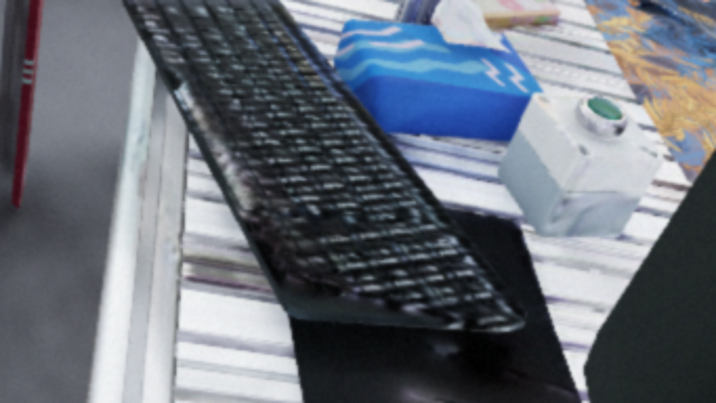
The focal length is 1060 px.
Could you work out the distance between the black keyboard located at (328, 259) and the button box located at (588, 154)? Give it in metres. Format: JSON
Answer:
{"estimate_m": 0.200}
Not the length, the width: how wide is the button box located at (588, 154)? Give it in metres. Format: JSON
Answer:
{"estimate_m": 0.095}
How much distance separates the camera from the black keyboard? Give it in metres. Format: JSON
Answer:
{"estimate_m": 0.593}
